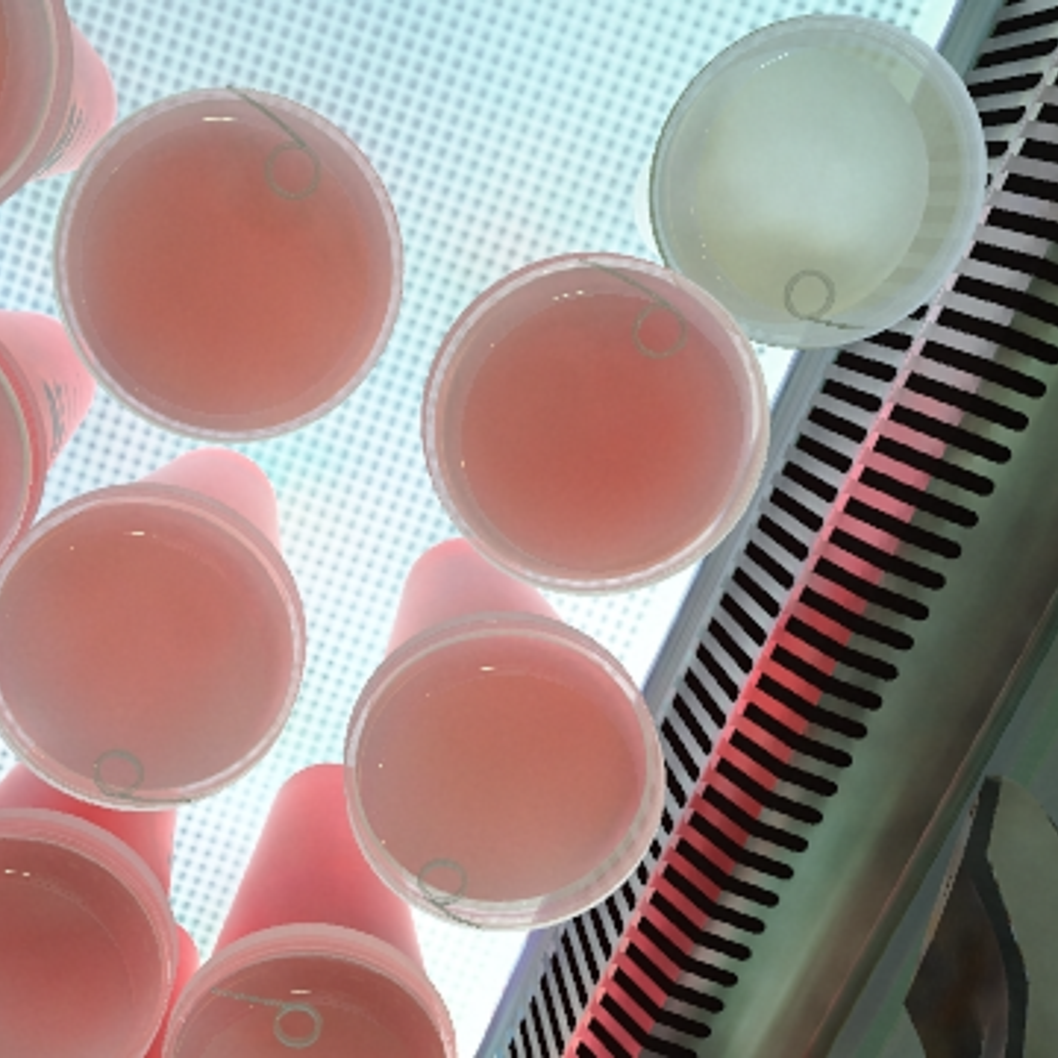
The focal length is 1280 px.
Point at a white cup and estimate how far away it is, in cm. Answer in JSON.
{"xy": [874, 136], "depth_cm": 34.7}
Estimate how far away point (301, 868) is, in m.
0.44
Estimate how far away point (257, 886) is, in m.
0.45
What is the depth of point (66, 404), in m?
0.43
